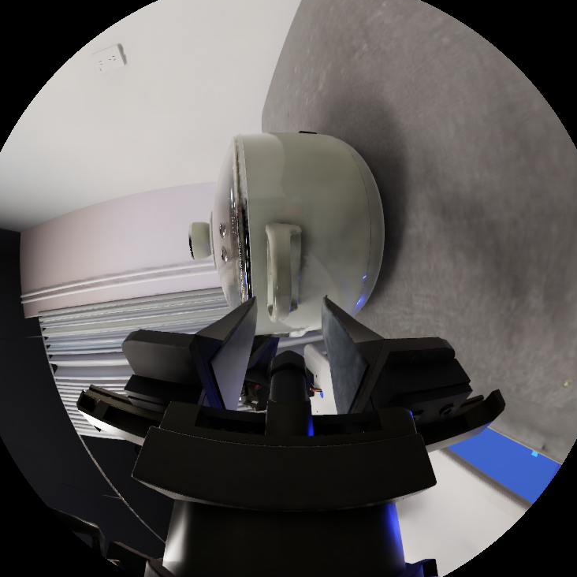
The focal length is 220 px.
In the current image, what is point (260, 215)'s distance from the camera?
0.146 meters

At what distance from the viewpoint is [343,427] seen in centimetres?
5.0

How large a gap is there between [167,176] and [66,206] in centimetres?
85.1

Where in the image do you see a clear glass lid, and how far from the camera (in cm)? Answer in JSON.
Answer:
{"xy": [205, 236], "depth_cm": 23.1}

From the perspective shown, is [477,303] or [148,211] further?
[148,211]

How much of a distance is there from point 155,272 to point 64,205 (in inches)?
36.10

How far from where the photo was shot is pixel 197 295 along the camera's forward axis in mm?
1328

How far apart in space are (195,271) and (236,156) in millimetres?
1290

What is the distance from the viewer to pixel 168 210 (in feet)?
4.083

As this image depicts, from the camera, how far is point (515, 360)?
0.257 feet

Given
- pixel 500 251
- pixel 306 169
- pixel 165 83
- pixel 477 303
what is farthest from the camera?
pixel 165 83

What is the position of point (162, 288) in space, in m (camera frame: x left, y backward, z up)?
(0.805, -1.265, 0.006)

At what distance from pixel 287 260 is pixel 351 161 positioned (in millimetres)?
114

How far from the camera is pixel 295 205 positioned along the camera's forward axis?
150mm

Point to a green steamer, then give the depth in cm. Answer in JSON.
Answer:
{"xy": [311, 258], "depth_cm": 16.2}

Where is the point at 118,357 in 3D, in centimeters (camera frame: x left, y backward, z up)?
(119.5, -118.6, -47.6)

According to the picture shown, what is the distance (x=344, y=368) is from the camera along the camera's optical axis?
0.087 m

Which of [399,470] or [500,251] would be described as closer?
[399,470]

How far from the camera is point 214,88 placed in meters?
0.505
